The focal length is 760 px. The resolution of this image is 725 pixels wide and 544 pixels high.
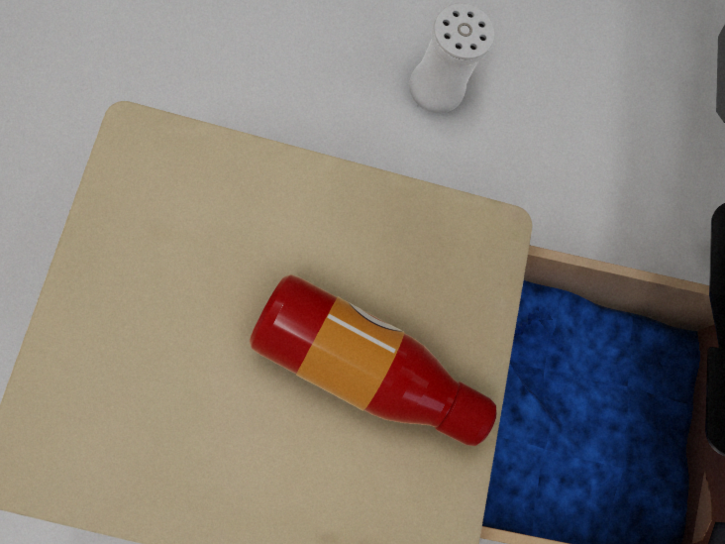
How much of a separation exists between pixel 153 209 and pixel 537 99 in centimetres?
24.2

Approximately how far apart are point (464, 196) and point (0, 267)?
22.0 cm

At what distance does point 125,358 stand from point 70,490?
0.146 ft

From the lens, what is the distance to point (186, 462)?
0.804 ft

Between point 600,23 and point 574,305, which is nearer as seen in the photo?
point 574,305

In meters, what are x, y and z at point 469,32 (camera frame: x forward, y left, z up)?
(0.362, -0.050, 0.112)

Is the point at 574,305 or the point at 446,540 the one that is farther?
the point at 574,305

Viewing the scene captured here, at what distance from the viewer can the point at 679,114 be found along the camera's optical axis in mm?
434

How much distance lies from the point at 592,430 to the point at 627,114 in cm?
19.8

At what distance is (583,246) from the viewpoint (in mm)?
403

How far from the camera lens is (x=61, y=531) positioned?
0.33 meters

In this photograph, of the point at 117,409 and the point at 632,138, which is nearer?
the point at 117,409

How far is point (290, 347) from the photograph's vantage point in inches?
9.24

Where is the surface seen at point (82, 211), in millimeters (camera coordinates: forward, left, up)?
(262, 97, 21)

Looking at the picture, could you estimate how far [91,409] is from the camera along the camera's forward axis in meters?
0.24

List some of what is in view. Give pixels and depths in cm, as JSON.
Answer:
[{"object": "white shaker", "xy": [470, 29], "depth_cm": 36.2}]

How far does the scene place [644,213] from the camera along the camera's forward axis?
16.29 inches

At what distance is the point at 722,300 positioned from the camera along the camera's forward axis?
22.1 centimetres
